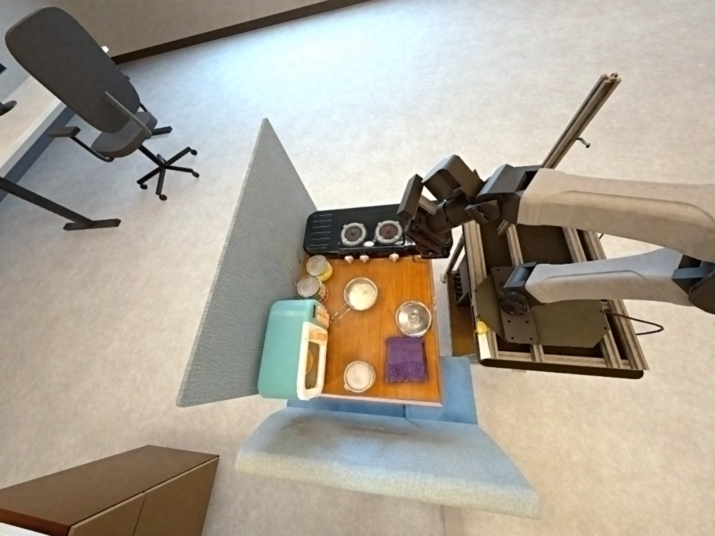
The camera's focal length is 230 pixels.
**Question:** Find the distance between the silver pot lid at (413, 323) and the camera. Answer in centimeters.
**Answer:** 61.8

**Question:** What's farther from the viewpoint: the yellow pineapple can at (313, 266) or the purple folded cloth at (405, 366)?
**Answer:** yellow pineapple can

**Question:** Is the distance from the camera to pixel (330, 443) greater than the distance to the silver metal pan at (357, 298)? Write 1 for yes and 0 for no.
**Answer:** 0

**Question:** Find the real distance, not the image one, between the purple folded cloth at (405, 366) and the yellow pineapple can at (313, 266). Answer in centimeters.
**Answer:** 38.3

**Question:** For my depth test, please say which of pixel (621, 383) and pixel (227, 436) is the farther object.
**Answer:** pixel (227, 436)

**Question:** Checking: how far is pixel (225, 423) from my camera right now in centimeters?
**Answer:** 125.4

